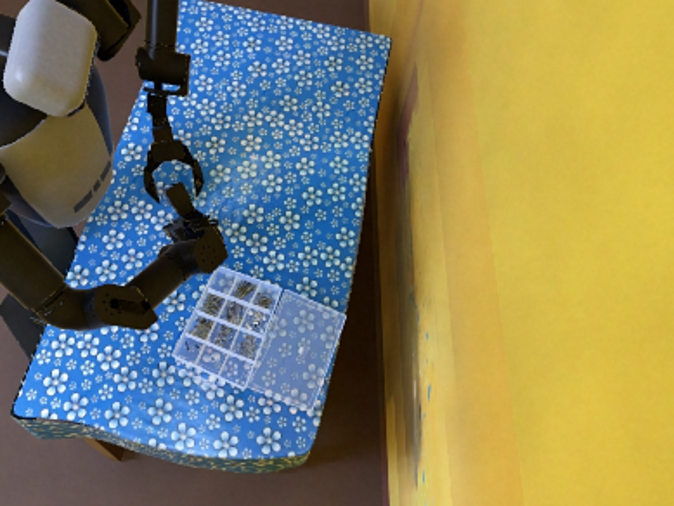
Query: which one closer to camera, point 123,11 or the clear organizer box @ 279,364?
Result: point 123,11
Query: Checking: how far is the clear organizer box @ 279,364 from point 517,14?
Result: 2.9 feet
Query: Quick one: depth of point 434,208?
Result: 5.1 feet
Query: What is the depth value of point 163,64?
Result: 5.0 feet
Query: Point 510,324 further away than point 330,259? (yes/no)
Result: no
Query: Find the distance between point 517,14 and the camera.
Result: 3.5 feet
